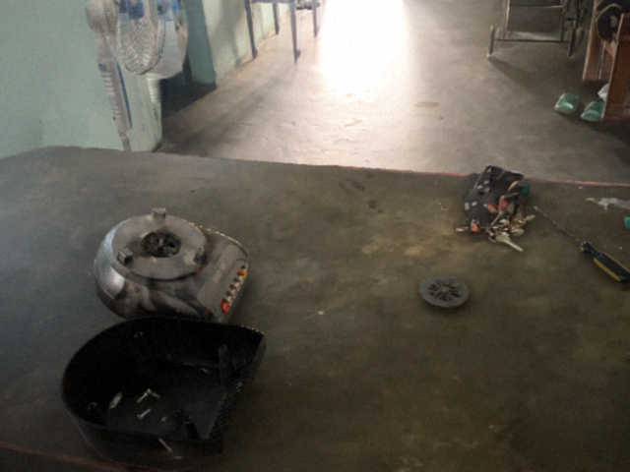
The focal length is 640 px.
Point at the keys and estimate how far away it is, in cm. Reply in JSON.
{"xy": [477, 200], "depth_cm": 90.8}
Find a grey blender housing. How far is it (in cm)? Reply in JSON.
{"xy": [191, 284], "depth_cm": 72.8}
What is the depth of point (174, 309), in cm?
71.0
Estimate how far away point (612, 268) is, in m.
0.783
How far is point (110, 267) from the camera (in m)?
0.719
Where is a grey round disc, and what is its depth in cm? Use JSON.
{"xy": [433, 289], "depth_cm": 77.8}
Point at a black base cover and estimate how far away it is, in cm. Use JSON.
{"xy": [198, 363], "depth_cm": 70.9}
